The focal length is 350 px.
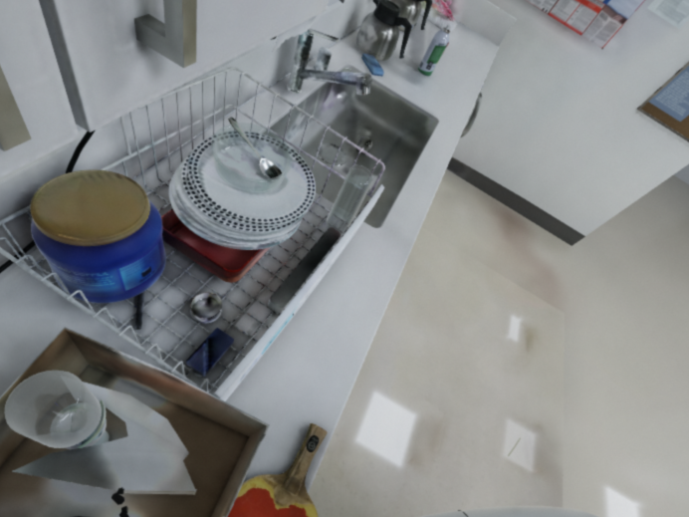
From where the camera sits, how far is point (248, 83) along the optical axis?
996mm

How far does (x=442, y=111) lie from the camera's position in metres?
1.43

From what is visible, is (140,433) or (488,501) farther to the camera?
(488,501)

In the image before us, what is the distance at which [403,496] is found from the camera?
1.38 meters

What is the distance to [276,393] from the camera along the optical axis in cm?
62.2

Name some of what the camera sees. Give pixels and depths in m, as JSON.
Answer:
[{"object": "small round container", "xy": [205, 303], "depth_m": 0.663}, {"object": "blue canister", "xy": [111, 262], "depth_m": 0.526}, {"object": "white dish rack", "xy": [231, 381], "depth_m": 0.487}, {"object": "steel carafe", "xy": [377, 32], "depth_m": 1.396}]

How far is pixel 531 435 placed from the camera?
1.72 metres

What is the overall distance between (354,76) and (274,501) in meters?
0.98

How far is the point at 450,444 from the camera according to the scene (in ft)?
5.13

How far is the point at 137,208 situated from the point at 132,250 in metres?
0.06

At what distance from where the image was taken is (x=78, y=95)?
20.3 centimetres

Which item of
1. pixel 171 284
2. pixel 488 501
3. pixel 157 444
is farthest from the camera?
pixel 488 501

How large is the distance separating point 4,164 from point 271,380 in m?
0.52

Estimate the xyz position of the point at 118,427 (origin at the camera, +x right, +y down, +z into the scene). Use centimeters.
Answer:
(-33.0, 24.8, 52.1)

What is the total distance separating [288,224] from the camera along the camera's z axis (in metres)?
0.73

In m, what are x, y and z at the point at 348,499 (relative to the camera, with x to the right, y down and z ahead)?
(0.018, 0.912, 1.317)

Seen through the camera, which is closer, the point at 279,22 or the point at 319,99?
the point at 279,22

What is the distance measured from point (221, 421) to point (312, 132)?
1.03m
